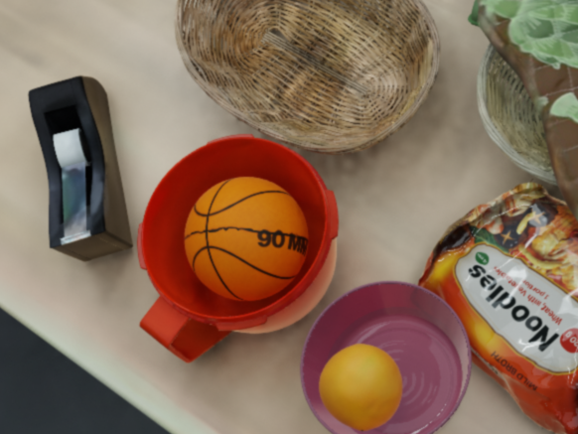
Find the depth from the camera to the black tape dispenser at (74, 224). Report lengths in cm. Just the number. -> 109
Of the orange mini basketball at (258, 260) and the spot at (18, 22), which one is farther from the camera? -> spot at (18, 22)
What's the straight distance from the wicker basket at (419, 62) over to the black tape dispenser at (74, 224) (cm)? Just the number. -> 28
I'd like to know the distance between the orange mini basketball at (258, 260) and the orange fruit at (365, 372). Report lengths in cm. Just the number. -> 11
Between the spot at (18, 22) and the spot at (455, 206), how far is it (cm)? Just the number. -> 42
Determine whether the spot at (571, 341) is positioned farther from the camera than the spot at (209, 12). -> no
